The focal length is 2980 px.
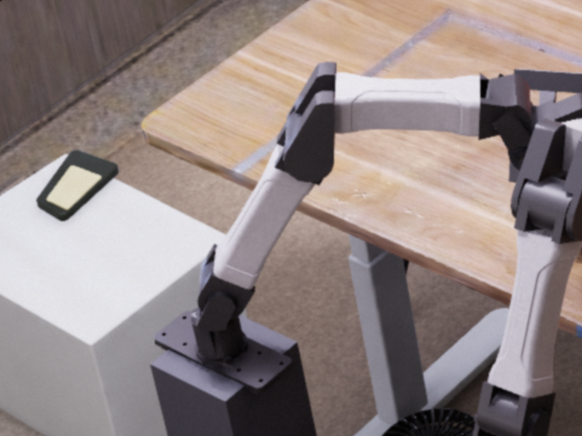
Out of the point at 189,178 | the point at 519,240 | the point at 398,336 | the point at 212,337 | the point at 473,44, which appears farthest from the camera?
the point at 189,178

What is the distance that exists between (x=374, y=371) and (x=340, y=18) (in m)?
0.72

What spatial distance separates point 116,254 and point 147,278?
9.5 centimetres

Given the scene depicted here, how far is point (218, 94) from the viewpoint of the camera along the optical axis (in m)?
4.43

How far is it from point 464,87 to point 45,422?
172.4cm

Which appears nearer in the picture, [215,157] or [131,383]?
[215,157]

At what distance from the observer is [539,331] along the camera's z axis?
3542 millimetres

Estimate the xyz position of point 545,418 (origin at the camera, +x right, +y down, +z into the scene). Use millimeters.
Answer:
(305, 241, 3576)

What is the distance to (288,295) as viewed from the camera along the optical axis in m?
5.43

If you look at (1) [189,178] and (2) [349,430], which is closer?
(2) [349,430]

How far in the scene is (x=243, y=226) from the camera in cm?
379.8

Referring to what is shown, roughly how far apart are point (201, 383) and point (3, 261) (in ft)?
4.16

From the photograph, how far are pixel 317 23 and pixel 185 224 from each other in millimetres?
687

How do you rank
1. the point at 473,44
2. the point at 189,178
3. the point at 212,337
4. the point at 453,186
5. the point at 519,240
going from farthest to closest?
the point at 189,178
the point at 473,44
the point at 453,186
the point at 212,337
the point at 519,240

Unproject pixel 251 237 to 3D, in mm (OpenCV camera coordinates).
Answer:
(-51, 25, 3805)

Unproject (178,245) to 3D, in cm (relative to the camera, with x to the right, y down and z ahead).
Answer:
(-19.1, 4.7, 507.3)

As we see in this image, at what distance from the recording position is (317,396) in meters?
5.20

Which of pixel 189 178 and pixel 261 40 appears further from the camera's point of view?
pixel 189 178

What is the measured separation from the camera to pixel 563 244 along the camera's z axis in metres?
3.51

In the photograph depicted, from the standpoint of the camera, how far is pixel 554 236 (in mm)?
3505

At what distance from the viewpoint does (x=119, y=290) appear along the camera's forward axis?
16.407ft

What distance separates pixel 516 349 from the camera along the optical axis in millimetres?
3555

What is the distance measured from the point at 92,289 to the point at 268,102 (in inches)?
29.28
